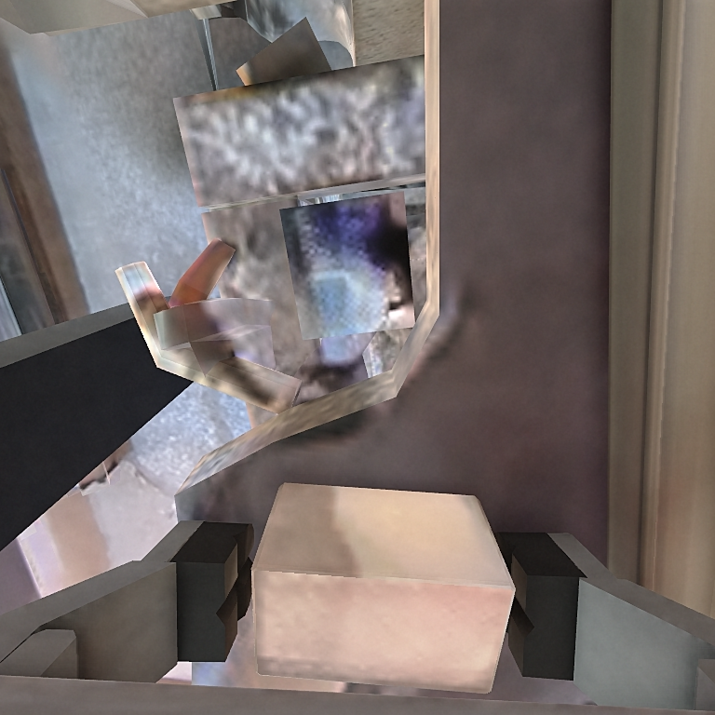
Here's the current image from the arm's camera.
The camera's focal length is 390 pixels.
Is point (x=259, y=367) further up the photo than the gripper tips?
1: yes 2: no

1

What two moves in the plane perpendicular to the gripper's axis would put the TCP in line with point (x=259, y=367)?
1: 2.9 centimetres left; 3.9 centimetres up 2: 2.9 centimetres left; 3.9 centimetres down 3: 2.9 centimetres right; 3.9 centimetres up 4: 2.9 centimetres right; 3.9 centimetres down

1

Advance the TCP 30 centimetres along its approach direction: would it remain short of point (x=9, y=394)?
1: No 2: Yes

1

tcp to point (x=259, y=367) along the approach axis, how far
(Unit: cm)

2.0 centimetres.

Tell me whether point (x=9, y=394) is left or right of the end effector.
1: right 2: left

2

